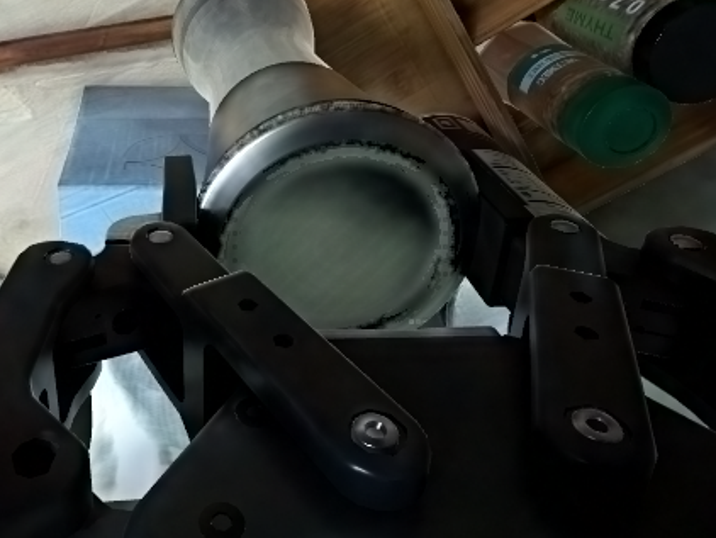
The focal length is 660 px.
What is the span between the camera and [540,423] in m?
0.092

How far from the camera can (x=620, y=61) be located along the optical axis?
0.352m

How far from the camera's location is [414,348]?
0.360ft

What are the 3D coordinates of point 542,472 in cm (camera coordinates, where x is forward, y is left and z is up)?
(9.4, -1.9, -2.3)

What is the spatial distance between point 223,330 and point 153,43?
1.056 feet

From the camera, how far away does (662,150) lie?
45.2 centimetres

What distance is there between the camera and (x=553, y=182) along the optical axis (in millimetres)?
472

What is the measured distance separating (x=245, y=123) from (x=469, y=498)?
90 millimetres

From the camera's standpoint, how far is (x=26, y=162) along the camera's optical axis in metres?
0.386

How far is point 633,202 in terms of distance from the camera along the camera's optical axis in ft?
1.548

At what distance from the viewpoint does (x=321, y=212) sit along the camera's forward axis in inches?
5.71

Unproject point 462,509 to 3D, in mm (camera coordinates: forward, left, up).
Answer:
(87, -9, -26)

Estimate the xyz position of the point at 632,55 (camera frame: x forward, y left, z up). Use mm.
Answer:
(343, -120, 104)

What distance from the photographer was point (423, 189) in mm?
148
